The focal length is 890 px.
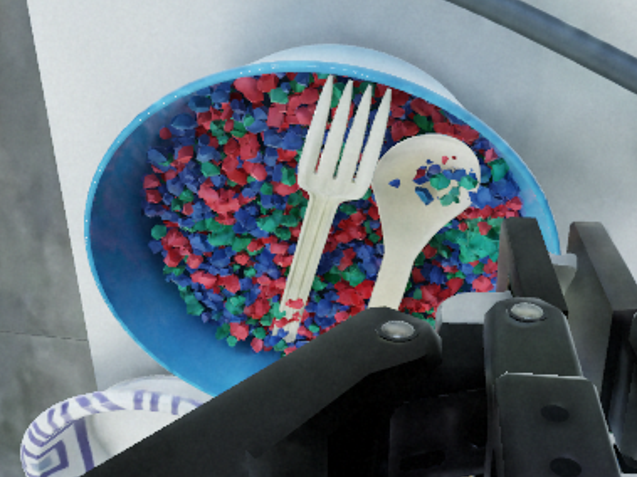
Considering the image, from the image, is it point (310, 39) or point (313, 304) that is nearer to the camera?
point (310, 39)

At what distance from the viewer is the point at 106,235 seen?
34.4 cm

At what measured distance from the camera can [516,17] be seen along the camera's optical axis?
22.8cm

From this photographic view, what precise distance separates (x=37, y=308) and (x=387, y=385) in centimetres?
175.0

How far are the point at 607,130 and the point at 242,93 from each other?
5.81 inches

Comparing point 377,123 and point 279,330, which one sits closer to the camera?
point 377,123

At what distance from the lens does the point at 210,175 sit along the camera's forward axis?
0.337 meters

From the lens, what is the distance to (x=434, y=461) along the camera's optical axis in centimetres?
12.2

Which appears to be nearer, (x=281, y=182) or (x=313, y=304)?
(x=281, y=182)

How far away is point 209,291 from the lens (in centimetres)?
37.4

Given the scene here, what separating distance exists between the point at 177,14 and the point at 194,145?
0.052 meters

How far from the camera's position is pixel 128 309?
364 millimetres

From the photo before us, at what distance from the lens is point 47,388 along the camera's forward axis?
193.0 cm

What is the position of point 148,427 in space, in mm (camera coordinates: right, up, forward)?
(-94, -105, 514)

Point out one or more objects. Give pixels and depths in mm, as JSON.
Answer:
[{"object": "beige fork", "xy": [318, 227], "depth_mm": 334}, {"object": "beige utensil", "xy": [399, 215], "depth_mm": 339}]

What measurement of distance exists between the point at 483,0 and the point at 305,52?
97 millimetres

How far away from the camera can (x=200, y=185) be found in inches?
13.61

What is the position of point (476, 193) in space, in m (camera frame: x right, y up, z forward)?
(0.058, 0.016, 0.323)
